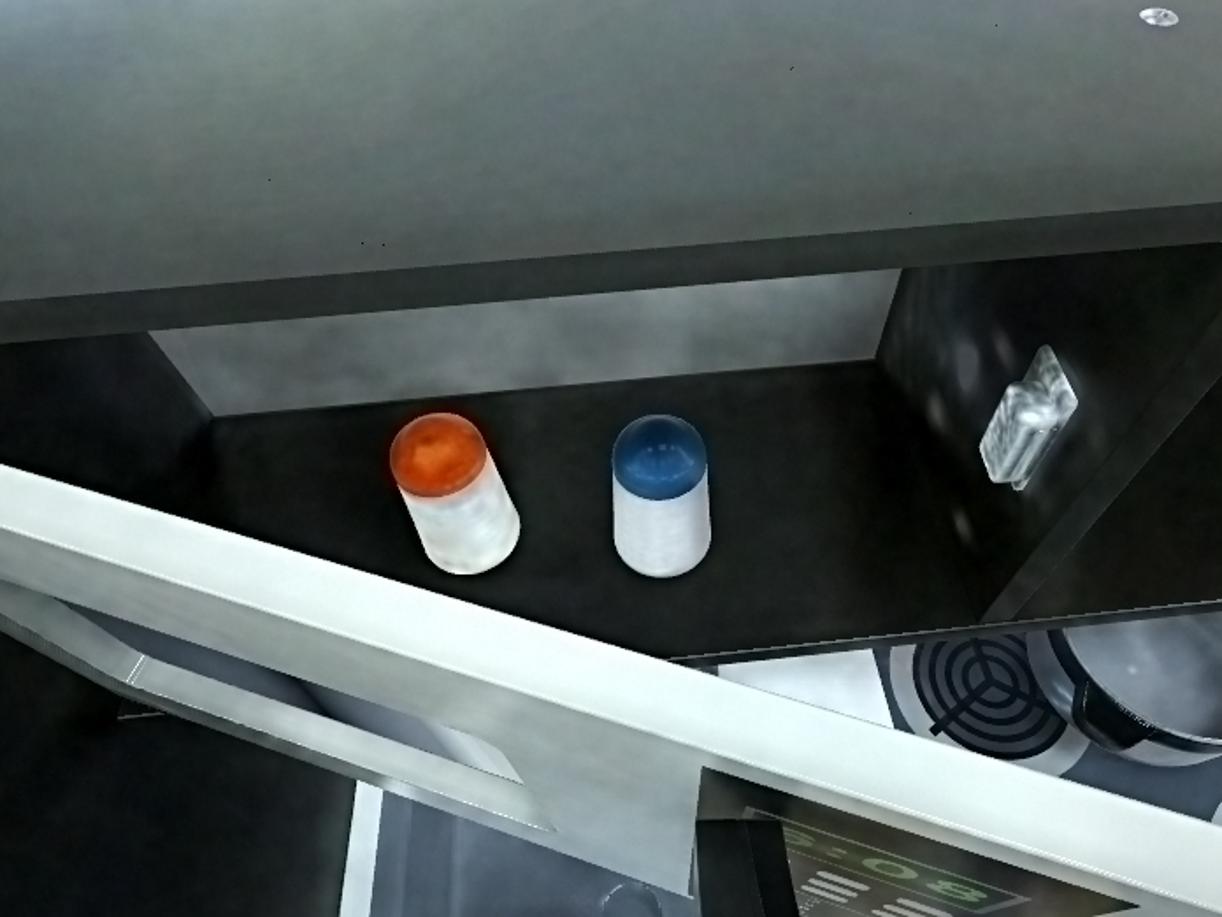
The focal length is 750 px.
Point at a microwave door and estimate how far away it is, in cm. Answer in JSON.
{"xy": [473, 726], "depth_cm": 11.1}
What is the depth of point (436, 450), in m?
0.220
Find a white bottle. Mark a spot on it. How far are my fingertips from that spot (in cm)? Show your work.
Where the fingertips would meet: at (739, 887), depth ≈ 10.1 cm
White bottle: at (427, 462), depth ≈ 21.9 cm
Ahead = object depth − fingertip depth = 21.9 − 10.1 = 11.8 cm
Right of the fingertips ≈ -7.9 cm
Down from the fingertips ≈ -5.9 cm
Straight-line distance = √(ahead² + right² + down²) = √(11.8² + (-7.9)² + (-5.9)²) = 15.4 cm
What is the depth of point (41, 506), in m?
0.103
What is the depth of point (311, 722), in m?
0.200
